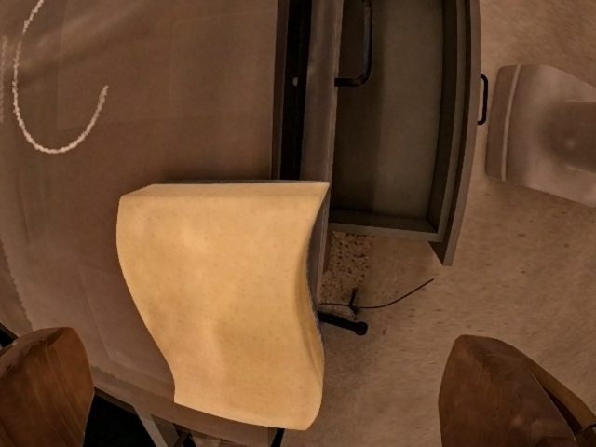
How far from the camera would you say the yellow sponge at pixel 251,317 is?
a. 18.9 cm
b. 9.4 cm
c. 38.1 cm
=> b.
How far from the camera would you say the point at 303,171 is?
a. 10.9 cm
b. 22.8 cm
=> b.
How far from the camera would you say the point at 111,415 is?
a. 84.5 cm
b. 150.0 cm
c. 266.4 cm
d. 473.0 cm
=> a.
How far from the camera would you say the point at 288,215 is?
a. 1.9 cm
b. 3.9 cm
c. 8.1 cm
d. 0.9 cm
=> c.
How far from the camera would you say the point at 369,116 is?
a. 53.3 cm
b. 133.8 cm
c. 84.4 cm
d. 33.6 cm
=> a.
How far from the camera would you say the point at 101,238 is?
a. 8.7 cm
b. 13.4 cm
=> b.
